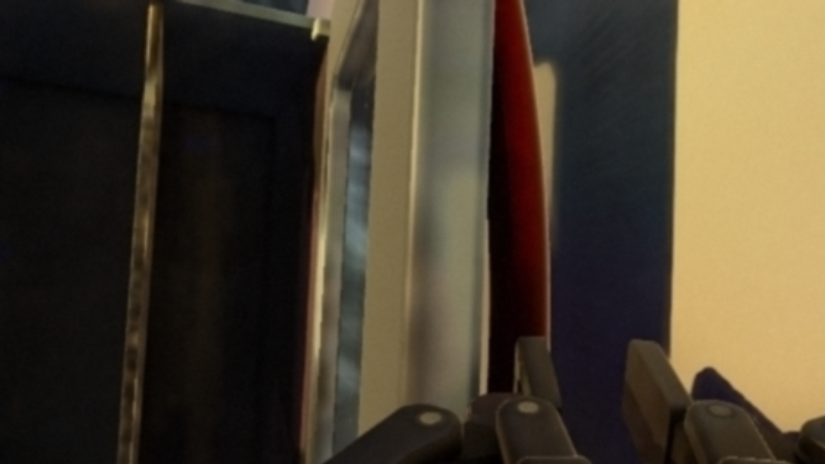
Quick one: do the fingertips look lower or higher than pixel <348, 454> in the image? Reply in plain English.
The fingertips are higher in the image.

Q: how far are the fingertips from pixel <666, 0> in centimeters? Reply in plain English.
The gap is 11.7 centimeters.

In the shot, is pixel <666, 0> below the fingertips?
No.

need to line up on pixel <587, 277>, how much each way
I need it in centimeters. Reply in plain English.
About 1.2 centimeters right and 0.5 centimeters up.

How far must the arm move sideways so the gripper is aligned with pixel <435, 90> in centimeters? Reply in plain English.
For pixel <435, 90>: 3.7 centimeters left.

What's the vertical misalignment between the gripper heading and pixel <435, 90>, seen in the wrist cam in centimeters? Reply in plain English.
Target offset 7.0 centimeters up.

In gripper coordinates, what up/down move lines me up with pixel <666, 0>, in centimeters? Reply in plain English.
Move 9.5 centimeters up.

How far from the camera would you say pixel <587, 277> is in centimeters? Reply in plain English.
It's about 23.2 centimeters away.

